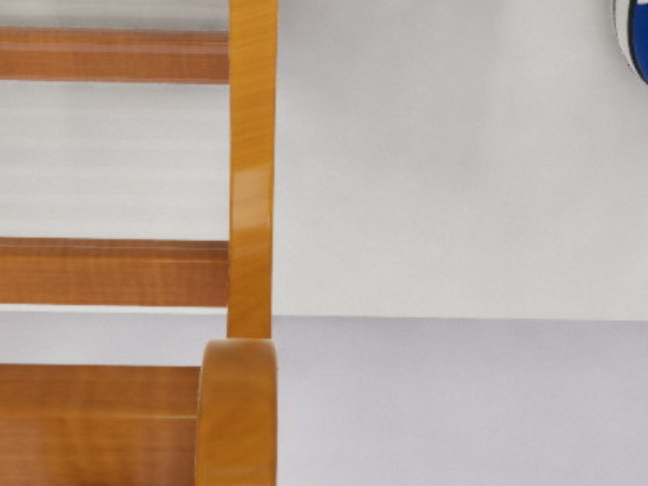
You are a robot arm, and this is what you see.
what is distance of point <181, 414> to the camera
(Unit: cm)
Approximately 14.2 cm.
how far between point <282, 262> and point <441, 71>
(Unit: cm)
Approximately 12.8 cm.
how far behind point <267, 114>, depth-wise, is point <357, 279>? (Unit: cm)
Approximately 27.0 cm.
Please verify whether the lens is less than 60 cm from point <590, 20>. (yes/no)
Yes.
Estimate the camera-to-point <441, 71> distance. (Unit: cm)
Approximately 44.5 cm.
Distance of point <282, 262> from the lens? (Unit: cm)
Approximately 51.1 cm.
